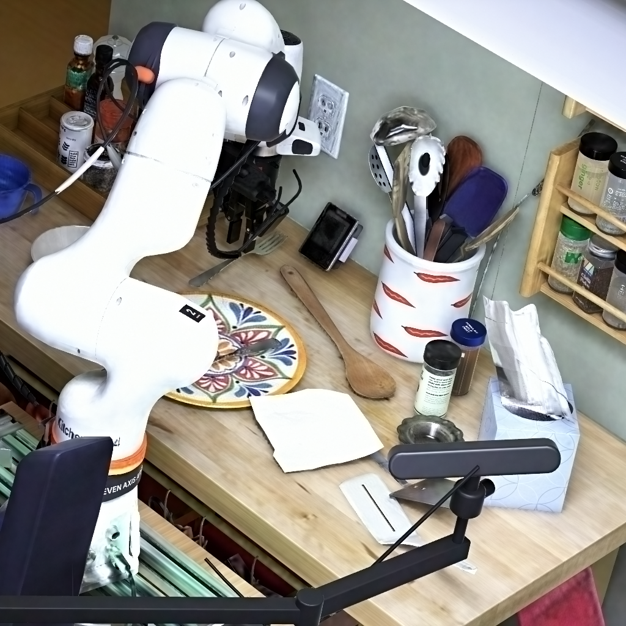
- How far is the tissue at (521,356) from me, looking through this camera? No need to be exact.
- Around 10 feet.
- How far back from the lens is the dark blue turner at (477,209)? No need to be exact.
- Around 11 feet.
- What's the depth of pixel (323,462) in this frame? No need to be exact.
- Around 11 feet.
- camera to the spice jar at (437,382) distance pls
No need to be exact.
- Around 11 feet.
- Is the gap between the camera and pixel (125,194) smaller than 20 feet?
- Yep.
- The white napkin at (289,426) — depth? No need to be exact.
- Around 11 feet.
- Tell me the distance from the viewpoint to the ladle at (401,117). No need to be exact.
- Around 11 feet.
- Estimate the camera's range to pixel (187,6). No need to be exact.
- Around 12 feet.
